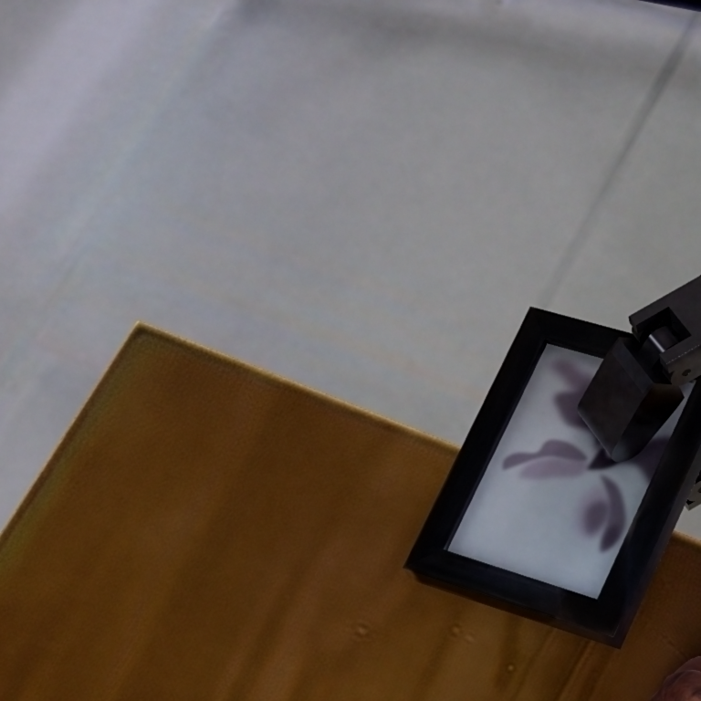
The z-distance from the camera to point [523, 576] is 1.20 m.
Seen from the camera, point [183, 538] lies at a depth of 1.33 m.
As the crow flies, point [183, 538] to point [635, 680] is 0.26 m.
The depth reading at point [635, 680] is 1.25 m.
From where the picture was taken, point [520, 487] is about 1.23 m away.
